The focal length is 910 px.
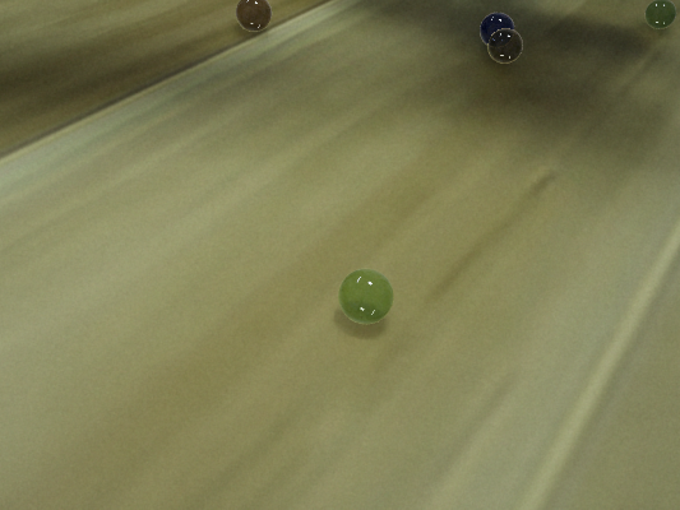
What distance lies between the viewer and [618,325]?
0.252m

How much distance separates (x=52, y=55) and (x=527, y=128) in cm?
17.5

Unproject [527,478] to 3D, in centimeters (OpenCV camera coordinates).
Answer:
(4.2, 5.0, 20.3)

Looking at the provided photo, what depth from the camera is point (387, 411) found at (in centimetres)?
21.2

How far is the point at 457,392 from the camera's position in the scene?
0.221 meters

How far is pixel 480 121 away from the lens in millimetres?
336

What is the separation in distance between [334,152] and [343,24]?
0.350ft

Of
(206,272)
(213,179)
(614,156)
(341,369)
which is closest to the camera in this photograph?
(341,369)

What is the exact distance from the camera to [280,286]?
24.1cm

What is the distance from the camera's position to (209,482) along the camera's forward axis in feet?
0.615

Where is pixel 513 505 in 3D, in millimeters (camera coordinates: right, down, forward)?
(37, 54, 196)

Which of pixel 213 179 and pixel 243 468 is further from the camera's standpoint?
pixel 213 179

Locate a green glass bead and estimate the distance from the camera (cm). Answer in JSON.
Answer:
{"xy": [653, 15], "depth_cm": 43.6}

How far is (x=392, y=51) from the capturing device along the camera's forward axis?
373 mm

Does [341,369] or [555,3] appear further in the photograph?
[555,3]

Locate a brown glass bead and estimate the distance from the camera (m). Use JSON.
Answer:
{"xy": [255, 15], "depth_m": 0.356}

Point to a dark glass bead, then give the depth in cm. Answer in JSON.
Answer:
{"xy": [503, 40], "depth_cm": 37.1}

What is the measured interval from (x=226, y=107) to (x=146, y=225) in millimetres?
75

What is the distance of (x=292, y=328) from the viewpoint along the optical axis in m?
0.229

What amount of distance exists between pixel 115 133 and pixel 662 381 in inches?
7.04
